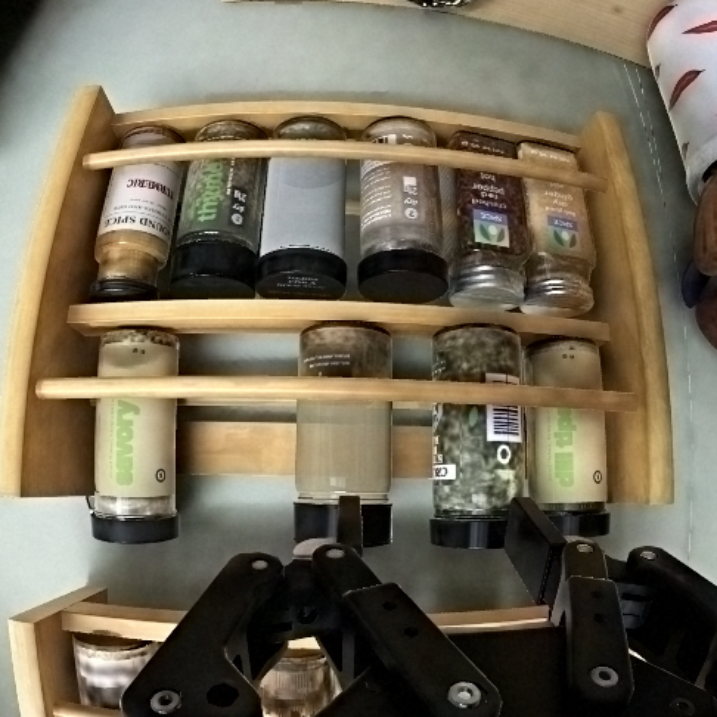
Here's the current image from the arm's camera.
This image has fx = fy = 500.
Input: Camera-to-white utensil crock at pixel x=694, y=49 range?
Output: ~291 millimetres
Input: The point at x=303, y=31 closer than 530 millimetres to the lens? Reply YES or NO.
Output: YES
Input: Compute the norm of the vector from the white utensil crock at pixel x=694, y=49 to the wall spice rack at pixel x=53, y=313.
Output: ~487 millimetres
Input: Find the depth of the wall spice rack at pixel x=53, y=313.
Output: ~217 millimetres
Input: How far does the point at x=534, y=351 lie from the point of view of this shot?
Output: ~255 millimetres
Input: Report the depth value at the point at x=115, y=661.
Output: ~189 millimetres
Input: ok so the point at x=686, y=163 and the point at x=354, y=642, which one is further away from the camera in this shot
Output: the point at x=686, y=163
